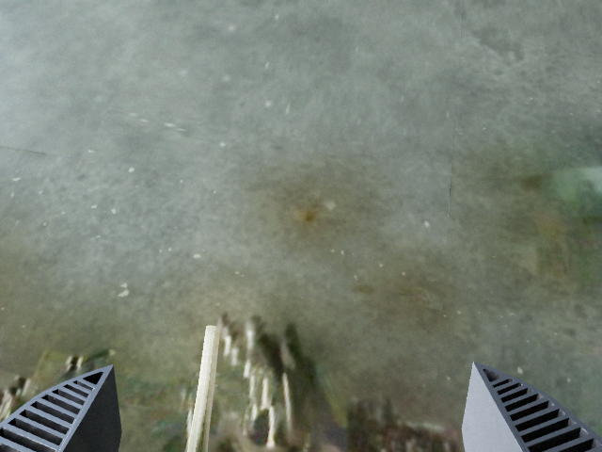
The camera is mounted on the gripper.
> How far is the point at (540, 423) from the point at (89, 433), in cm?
roughly 10.7 cm
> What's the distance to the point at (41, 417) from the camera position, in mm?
roughly 132 mm
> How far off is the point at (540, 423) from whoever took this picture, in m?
roughly 0.132 m
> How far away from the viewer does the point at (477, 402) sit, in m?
roughly 0.146 m
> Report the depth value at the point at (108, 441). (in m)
roughly 0.148 m
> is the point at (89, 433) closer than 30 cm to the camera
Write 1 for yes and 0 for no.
1
